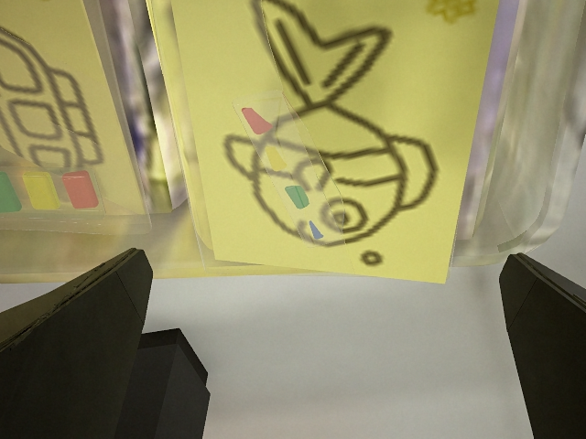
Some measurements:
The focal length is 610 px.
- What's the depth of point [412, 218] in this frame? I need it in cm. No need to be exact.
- That's 20 centimetres.
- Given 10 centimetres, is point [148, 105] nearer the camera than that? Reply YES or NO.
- NO.
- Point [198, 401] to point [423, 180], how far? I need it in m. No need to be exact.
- It comes to 0.23 metres.
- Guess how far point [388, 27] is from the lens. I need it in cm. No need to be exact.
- Roughly 16 centimetres from the viewpoint.
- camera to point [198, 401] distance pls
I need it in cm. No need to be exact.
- 37 centimetres or so.
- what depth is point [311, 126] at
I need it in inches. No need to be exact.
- Looks like 7 inches.
